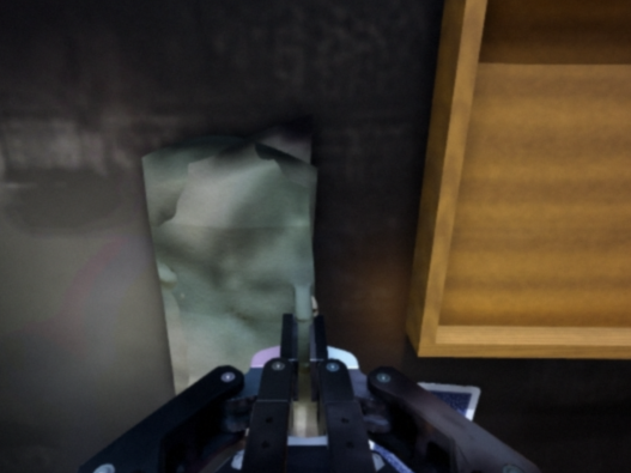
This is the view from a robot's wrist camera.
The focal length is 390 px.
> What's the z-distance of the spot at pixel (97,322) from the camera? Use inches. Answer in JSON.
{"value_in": 8.5}
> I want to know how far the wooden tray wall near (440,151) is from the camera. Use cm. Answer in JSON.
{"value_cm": 17.5}
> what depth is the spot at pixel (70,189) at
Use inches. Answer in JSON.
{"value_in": 7.5}
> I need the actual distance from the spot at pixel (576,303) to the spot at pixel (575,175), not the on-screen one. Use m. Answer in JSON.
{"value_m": 0.072}
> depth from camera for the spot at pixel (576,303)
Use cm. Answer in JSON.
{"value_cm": 21.6}
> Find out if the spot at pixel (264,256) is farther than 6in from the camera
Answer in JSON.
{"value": true}
